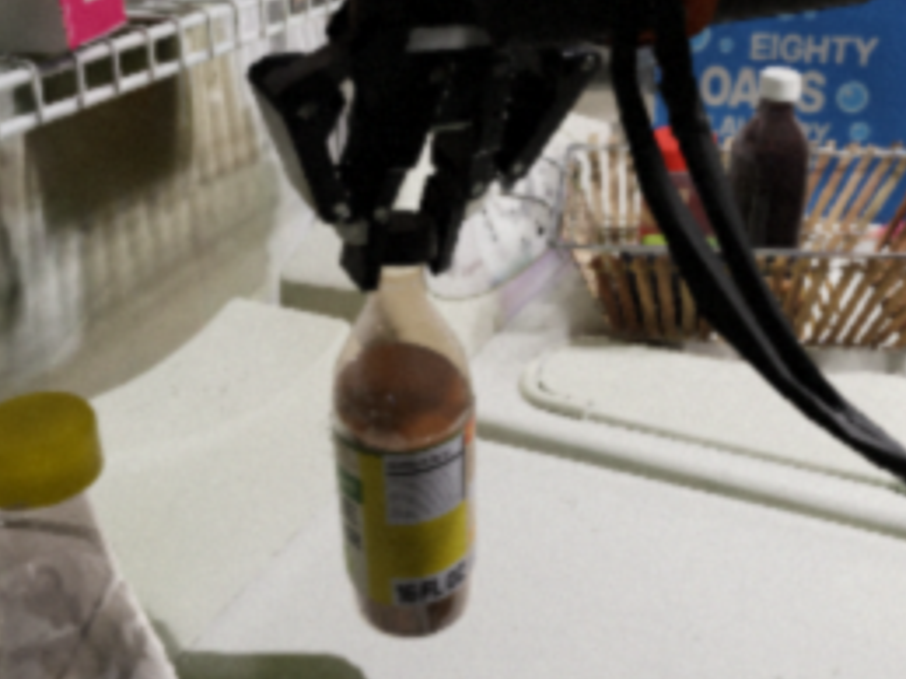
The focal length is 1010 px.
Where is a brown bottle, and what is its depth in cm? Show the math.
Position in the image: (421, 414)
Edge pixels: (333, 451), (474, 451)
Apparent size = 474 - 333 = 141 px
Physical size ≈ 6.0 cm
Depth = focal length × physical size / apparent size = 1010 × 6.0 / 141 = 43.0 cm
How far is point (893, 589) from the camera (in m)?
0.556
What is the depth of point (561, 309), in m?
0.871
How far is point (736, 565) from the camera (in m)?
0.579
